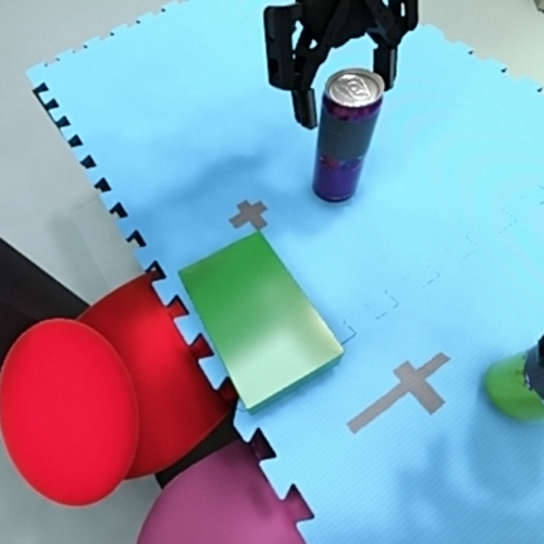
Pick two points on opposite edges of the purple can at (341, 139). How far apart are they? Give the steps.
Actual span: about 14.5 cm
Edges: (326, 201), (359, 68)
Span in pixels = sqrt((359 - 326)^2 + (201 - 68)^2) = 137 px
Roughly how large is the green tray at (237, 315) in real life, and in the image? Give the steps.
Actual span: about 16.3 cm
Edges: (226, 245), (299, 387)
Span in pixels = sqrt((299 - 226)^2 + (387 - 245)^2) = 160 px
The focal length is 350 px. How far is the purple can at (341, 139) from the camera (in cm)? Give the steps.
Distance from the camera = focal length * actual span / span in pixels = 350 * 14.5 / 137 = 37.0 cm
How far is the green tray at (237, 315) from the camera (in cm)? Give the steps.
Distance from the camera = focal length * actual span / span in pixels = 350 * 16.3 / 160 = 35.7 cm
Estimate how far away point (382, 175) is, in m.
0.46
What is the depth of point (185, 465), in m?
0.41
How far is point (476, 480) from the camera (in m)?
0.30
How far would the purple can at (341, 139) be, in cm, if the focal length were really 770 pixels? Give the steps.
Distance from the camera = focal length * actual span / span in pixels = 770 * 14.5 / 137 = 81.5 cm
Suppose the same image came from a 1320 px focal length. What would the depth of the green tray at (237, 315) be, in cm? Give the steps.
Distance from the camera = focal length * actual span / span in pixels = 1320 * 16.3 / 160 = 134.5 cm
